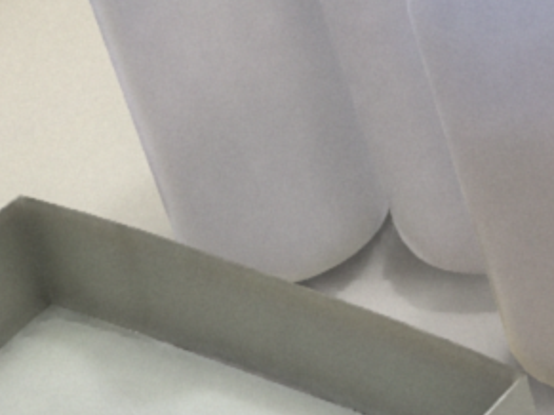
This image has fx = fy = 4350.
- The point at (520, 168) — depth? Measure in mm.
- 891 mm.
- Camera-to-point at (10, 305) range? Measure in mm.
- 994 mm.
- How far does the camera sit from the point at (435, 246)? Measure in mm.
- 971 mm.
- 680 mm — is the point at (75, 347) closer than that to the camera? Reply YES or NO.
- NO.
